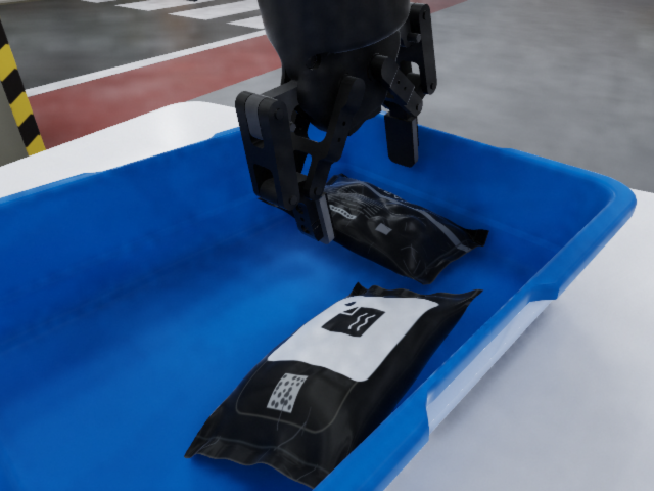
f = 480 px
how far away is the black package at [364, 219] from the camera in this shot
No need to be exact. Reply in plain English.

In camera coordinates, the black package at [364, 219] has a depth of 31 centimeters.

Depth to pixel [236, 205], please. No need to be exact. Reply in plain English.

Pixel [236, 205] is at a depth of 34 centimeters.

How far is pixel [465, 295] to the black package at [364, 219]? No need to be exact. Reply in plain English.

The distance from pixel [465, 295] to the black package at [364, 219] is 9 centimeters.

How far off is pixel [386, 103] from whoever took this picture? No need to be exact. Reply in plain English.

Along the camera's viewing axis, pixel [386, 103] is 32 centimeters out.

Is the camera closer to pixel [126, 177] than to pixel [465, 295]?

No

Distance from camera to pixel [422, 335]: does it exceed 10 centimeters?

Yes

Length of the straight line joining pixel [126, 177] and pixel [236, 205]? No need to be exact. Reply in plain English.

The distance separating pixel [126, 177] and pixel [236, 205] is roughly 8 centimeters.

If I'm looking through this camera, how far away is pixel [432, 265]? No need to be exact. Reply in plain English.

Pixel [432, 265] sits 29 centimeters from the camera.

